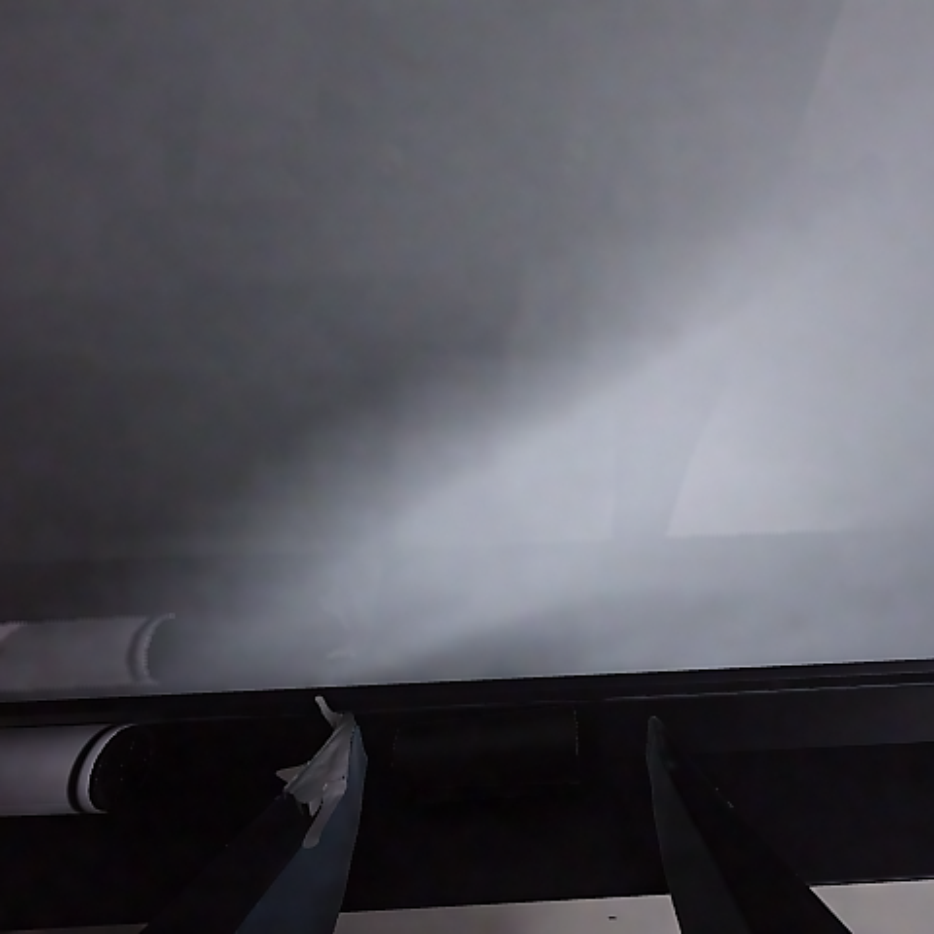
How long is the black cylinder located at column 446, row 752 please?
3.6 centimeters
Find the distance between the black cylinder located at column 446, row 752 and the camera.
9.6 centimeters
